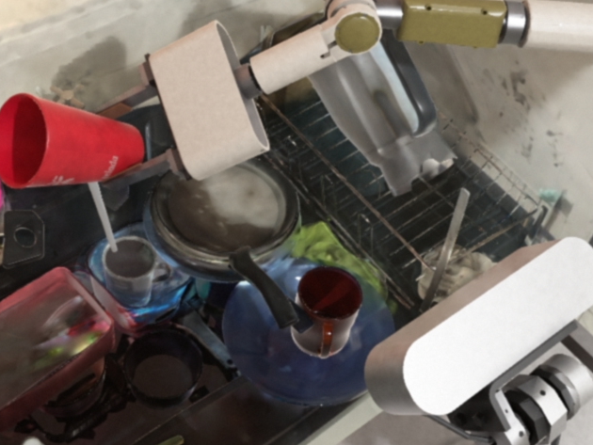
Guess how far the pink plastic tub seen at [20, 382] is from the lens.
In this image, the depth of the pink plastic tub seen at [20, 382] is roughly 1.39 meters.
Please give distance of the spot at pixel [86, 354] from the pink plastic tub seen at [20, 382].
Taking depth into account, the spot at pixel [86, 354] and the pink plastic tub seen at [20, 382] are 0.09 meters apart.
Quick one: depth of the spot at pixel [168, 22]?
The depth at the spot at pixel [168, 22] is 1.43 meters.
